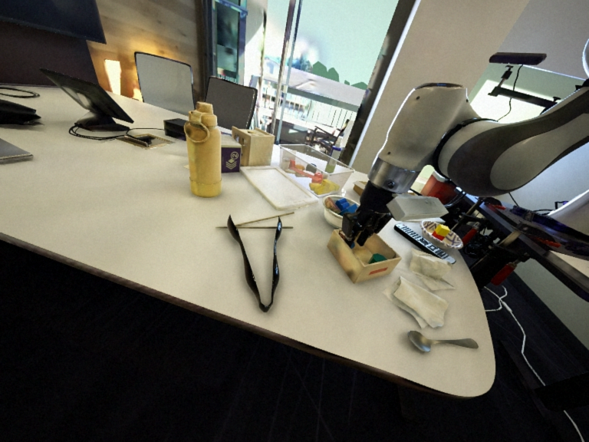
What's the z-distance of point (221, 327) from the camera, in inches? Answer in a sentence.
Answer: It's about 39.6 inches away.
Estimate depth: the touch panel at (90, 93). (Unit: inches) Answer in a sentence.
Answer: It's roughly 30.0 inches from the lens.
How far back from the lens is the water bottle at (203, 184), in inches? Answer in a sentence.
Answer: Its depth is about 22.9 inches.
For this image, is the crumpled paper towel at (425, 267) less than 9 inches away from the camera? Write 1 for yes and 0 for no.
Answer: 0
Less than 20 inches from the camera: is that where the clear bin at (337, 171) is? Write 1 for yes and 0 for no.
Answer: 0
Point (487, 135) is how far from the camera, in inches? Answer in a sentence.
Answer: It's about 10.0 inches away.
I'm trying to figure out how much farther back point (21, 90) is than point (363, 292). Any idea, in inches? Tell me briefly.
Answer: Roughly 22.0 inches.
